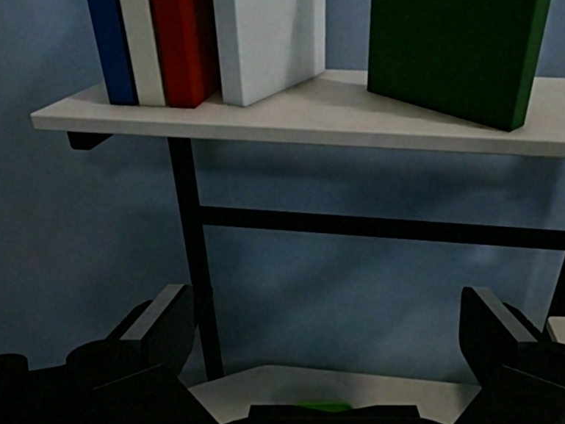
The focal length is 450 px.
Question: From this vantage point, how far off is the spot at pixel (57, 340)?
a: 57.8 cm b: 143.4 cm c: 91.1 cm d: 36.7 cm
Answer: c: 91.1 cm

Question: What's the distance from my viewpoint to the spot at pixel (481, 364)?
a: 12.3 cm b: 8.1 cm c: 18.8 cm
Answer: a: 12.3 cm

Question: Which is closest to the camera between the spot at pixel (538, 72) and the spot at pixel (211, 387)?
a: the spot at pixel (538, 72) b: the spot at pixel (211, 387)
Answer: a: the spot at pixel (538, 72)

